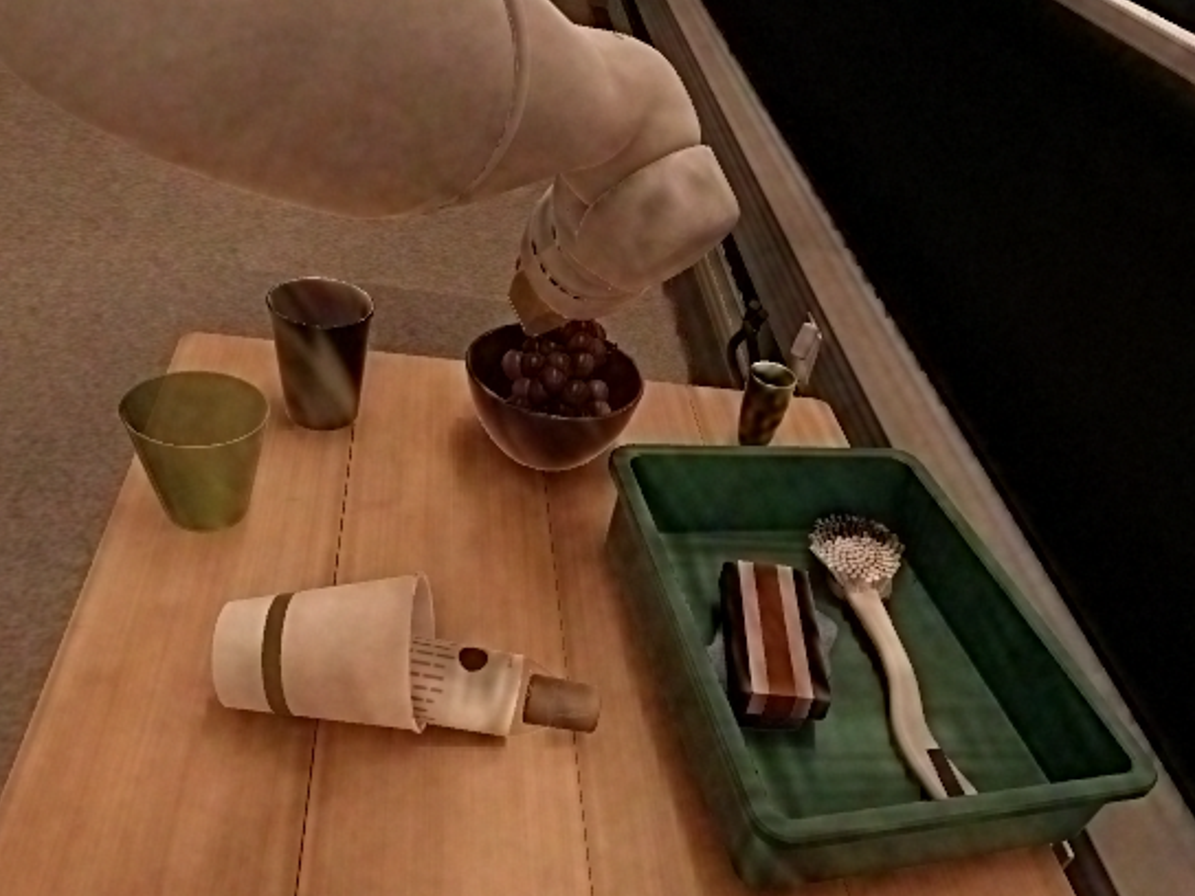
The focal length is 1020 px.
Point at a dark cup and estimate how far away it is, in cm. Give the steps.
Pixel: (306, 350)
Edge pixels: (319, 277), (319, 430)
Apparent size = 430 - 277 = 153 px
True size ≈ 11.7 cm
Depth = focal length × true size / apparent size = 1020 × 11.7 / 153 = 78.0 cm
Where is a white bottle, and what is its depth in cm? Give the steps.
Pixel: (510, 708)
Edge pixels: (472, 730), (487, 648)
Apparent size = √((487 - 472)² + (730 - 648)²) = 83 px
True size ≈ 4.8 cm
Depth = focal length × true size / apparent size = 1020 × 4.8 / 83 = 59.0 cm
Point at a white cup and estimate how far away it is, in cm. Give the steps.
Pixel: (304, 637)
Edge pixels: (215, 631), (408, 651)
Apparent size = √((408 - 215)² + (651 - 631)²) = 194 px
True size ≈ 10.8 cm
Depth = focal length × true size / apparent size = 1020 × 10.8 / 194 = 56.8 cm
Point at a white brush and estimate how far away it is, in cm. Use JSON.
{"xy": [853, 545], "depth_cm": 77.4}
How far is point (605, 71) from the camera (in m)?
0.436
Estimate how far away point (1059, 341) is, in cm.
97.4
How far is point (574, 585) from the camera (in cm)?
73.4
